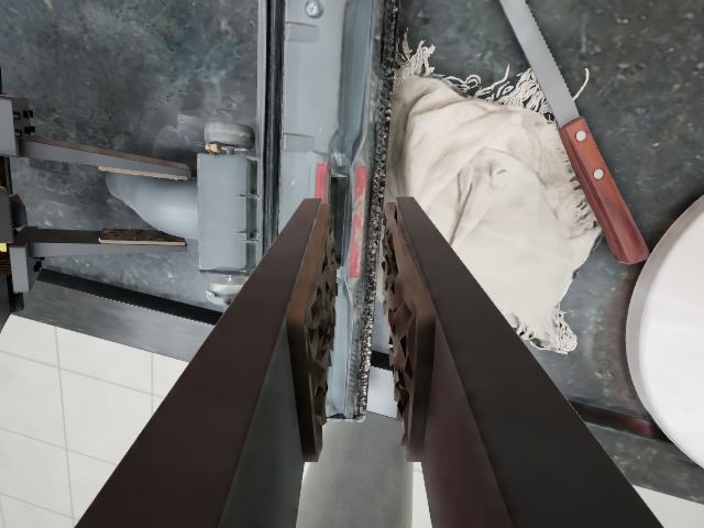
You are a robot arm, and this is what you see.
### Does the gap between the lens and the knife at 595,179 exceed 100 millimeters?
yes

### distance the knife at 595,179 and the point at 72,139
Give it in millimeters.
roughly 375 millimeters

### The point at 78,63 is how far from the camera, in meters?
About 0.263 meters.

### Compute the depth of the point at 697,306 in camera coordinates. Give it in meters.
About 0.205 meters.

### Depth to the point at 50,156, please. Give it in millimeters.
Roughly 180 millimeters from the viewpoint.

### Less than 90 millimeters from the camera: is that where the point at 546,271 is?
no

